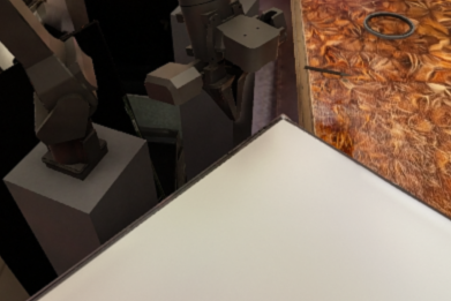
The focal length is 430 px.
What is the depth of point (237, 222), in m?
0.448
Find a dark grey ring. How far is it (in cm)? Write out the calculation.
Position in the image: (383, 14)
Opposite edges: (363, 25), (414, 25)
Size in pixels = 414 - 363 = 51 px
True size ~ 9.3 cm
Distance = focal length * true size / size in pixels = 430 * 9.3 / 51 = 78.4 cm
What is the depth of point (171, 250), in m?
0.426
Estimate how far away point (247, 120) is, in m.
1.118
